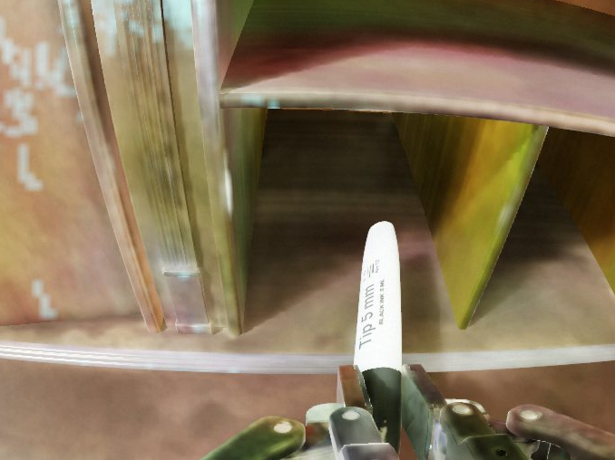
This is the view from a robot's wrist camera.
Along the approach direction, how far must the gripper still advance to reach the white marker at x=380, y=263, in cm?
4.8 cm
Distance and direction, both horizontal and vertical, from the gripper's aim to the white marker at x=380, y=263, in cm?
right by 0.9 cm; up by 4.0 cm
